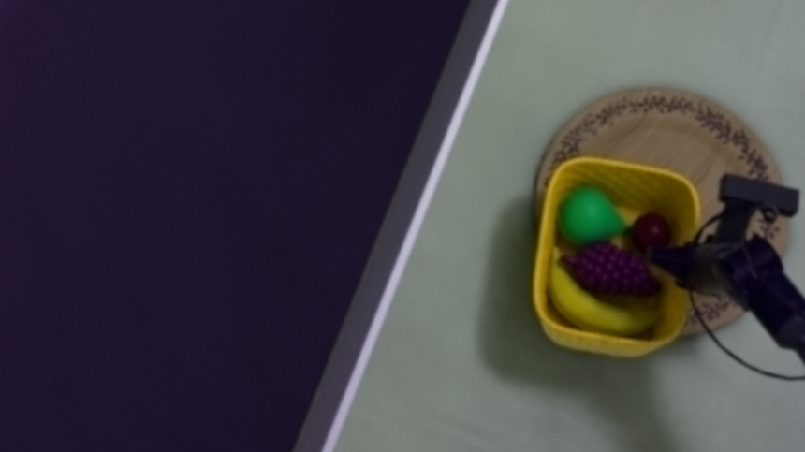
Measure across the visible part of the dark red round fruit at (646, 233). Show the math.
Physical size: about 5.1 cm
Edge pixels: (629, 240), (670, 224)
Size in the image = sqrt((670 - 629)^2 + (240 - 224)^2) = 44 px
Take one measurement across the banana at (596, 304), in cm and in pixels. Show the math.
Physical size: about 12.5 cm
Edge pixels: (548, 275), (639, 331)
Size in the image = sqrt((639 - 548)^2 + (331 - 275)^2) = 107 px
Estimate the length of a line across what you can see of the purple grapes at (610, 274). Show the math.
Physical size: about 5.9 cm
Edge pixels: (609, 294), (613, 244)
Size in the image = sqrt((613 - 609)^2 + (294 - 244)^2) = 50 px
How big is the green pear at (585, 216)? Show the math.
Physical size: about 7.1 cm
Edge pixels: (567, 195), (606, 240)
Size in the image = sqrt((606 - 567)^2 + (240 - 195)^2) = 60 px
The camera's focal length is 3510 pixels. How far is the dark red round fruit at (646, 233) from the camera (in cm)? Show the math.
Distance from the camera = focal length * physical size / size in the image = 3510 * 5.1 / 44 = 406.8 cm
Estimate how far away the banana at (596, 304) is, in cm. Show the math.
Distance from the camera = focal length * physical size / size in the image = 3510 * 12.5 / 107 = 410.0 cm
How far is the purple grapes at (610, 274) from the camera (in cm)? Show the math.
Distance from the camera = focal length * physical size / size in the image = 3510 * 5.9 / 50 = 414.2 cm
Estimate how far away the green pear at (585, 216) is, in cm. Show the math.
Distance from the camera = focal length * physical size / size in the image = 3510 * 7.1 / 60 = 415.4 cm
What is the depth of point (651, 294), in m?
4.147
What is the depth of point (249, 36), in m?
5.019
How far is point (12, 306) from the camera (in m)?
4.839
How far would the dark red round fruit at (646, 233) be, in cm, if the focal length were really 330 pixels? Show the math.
Distance from the camera = focal length * physical size / size in the image = 330 * 5.1 / 44 = 38.2 cm
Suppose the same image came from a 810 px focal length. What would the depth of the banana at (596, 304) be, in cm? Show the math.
Distance from the camera = focal length * physical size / size in the image = 810 * 12.5 / 107 = 94.6 cm
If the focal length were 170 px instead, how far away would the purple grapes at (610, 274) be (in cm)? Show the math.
Distance from the camera = focal length * physical size / size in the image = 170 * 5.9 / 50 = 20.1 cm
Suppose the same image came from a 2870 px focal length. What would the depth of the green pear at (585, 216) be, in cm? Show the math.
Distance from the camera = focal length * physical size / size in the image = 2870 * 7.1 / 60 = 339.6 cm
